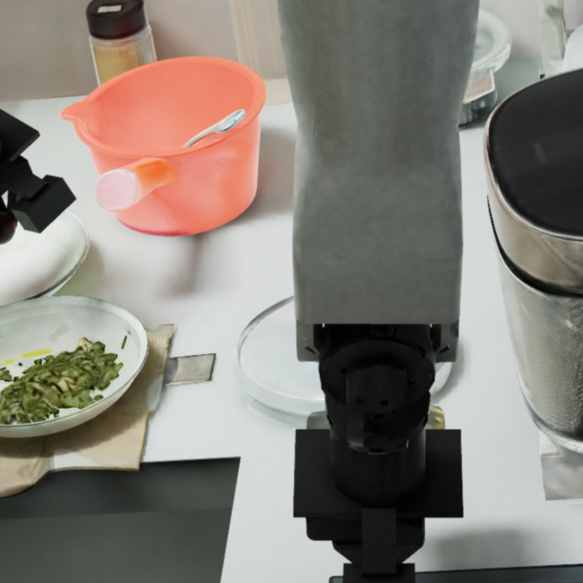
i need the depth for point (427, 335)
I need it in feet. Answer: 4.8
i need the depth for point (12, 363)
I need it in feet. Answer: 6.8
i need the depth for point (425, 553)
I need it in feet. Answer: 6.0
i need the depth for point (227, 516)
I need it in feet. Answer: 6.7
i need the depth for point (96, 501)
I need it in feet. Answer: 6.5
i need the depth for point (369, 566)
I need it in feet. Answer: 4.9
